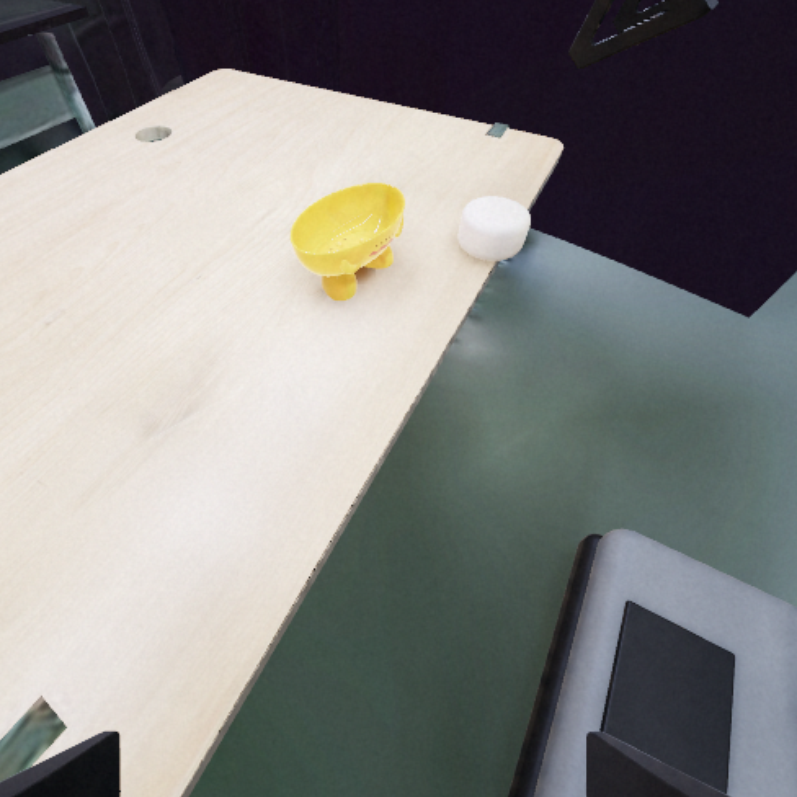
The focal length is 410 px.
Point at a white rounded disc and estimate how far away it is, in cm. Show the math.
Pixel: (503, 239)
Edges: (460, 222), (525, 235)
Size in the image = √((525 − 460)² + (235 − 222)²) = 66 px
Real size ≈ 6.3 cm
Distance from the camera = focal length × real size ÷ size in the image = 410 × 6.3 ÷ 66 = 39.1 cm
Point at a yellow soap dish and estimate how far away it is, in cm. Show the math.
Pixel: (343, 232)
Edges: (325, 196), (384, 267)
Size in the image = √((384 − 325)² + (267 − 196)²) = 92 px
Real size ≈ 8.4 cm
Distance from the camera = focal length × real size ÷ size in the image = 410 × 8.4 ÷ 92 = 37.4 cm
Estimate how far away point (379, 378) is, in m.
0.33
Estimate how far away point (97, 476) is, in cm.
28.4
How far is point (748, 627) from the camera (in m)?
0.63
